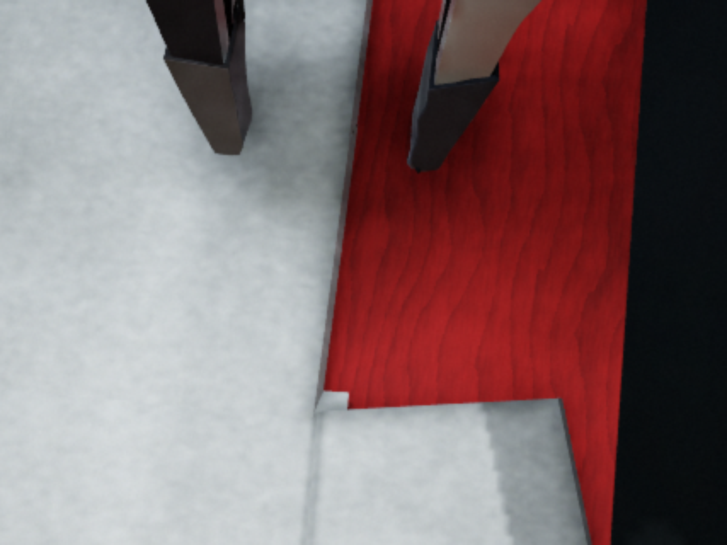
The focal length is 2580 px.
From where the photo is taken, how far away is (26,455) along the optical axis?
50.4cm

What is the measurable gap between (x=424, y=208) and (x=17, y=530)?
0.111 metres

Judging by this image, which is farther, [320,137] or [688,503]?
[688,503]

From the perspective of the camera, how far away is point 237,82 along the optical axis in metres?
0.519

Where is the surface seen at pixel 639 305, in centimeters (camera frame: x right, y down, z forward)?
(6.7, 0.8, 62.5)

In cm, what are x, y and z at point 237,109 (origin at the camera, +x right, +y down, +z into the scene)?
(-2.5, -3.3, 51.8)

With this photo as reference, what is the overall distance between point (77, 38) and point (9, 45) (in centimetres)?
1.5

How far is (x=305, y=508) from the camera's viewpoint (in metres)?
0.498

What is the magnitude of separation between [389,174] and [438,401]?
0.056m

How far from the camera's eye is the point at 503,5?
1.610ft

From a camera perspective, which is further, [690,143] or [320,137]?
[690,143]

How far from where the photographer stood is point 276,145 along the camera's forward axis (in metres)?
0.543

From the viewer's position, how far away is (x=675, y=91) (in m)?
0.659

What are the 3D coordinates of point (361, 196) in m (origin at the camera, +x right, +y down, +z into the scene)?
(0.000, -0.016, 0.542)

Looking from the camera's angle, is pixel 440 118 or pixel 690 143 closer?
pixel 440 118

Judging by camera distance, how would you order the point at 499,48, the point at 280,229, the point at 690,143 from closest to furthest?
the point at 499,48 → the point at 280,229 → the point at 690,143

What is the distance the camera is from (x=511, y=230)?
0.538m

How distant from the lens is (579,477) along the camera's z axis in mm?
507

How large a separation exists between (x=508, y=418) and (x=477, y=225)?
0.049m

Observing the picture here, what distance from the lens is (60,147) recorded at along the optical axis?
543 mm

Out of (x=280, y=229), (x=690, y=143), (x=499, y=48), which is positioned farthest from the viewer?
(x=690, y=143)

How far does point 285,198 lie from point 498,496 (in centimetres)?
8.1

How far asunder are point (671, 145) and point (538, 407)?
158mm
